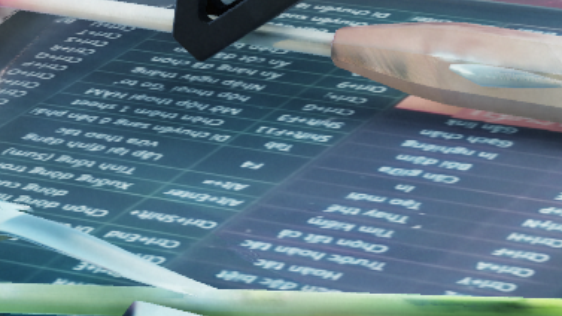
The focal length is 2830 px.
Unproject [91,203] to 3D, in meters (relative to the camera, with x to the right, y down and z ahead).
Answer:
(-0.058, 0.014, 0.869)

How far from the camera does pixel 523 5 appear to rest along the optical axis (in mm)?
1044

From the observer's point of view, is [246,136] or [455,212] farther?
[246,136]

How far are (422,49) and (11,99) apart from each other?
0.477ft

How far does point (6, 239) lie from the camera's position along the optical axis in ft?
2.668

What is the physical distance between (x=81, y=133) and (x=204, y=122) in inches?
1.61

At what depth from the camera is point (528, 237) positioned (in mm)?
830

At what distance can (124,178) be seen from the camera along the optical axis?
888 millimetres

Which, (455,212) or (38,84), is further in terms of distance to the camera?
(38,84)

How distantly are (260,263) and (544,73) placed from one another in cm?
13.1

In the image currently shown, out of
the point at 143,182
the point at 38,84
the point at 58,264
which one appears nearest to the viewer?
the point at 58,264

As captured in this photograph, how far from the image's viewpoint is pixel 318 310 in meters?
0.758

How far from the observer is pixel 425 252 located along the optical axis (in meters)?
0.822

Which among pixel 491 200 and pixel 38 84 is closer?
pixel 491 200

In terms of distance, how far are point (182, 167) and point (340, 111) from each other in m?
0.069

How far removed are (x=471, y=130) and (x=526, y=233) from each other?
88 mm

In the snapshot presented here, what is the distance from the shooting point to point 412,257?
0.820 meters

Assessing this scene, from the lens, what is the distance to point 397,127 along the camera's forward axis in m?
0.920

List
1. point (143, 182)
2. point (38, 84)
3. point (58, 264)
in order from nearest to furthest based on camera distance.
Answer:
1. point (58, 264)
2. point (143, 182)
3. point (38, 84)

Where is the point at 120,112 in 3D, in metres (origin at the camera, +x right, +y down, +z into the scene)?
(-0.054, -0.015, 0.944)

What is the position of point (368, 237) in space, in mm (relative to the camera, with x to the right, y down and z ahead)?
(26, 24, 834)

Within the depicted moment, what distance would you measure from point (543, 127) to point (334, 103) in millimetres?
73

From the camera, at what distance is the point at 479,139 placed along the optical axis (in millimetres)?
907
